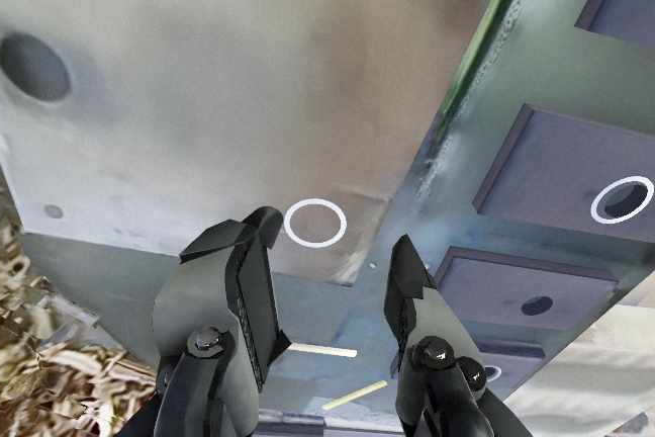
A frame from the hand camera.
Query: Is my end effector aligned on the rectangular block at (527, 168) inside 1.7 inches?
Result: no
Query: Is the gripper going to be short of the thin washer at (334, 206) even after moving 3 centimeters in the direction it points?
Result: no
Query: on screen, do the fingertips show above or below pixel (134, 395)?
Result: above
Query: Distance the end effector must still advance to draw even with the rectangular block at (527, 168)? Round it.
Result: approx. 3 centimeters
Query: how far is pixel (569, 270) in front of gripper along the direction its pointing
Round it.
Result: approx. 3 centimeters
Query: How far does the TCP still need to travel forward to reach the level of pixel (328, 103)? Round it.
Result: approx. 2 centimeters
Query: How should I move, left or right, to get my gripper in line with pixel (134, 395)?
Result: left
